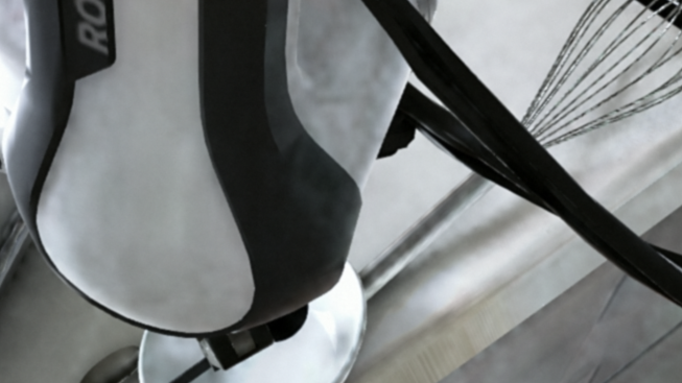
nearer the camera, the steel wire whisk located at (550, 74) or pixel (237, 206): pixel (237, 206)
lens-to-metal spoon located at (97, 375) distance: 694mm
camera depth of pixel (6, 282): 774mm
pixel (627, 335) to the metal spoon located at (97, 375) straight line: 352mm
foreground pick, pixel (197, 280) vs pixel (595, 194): pixel (197, 280)
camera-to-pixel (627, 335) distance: 764mm
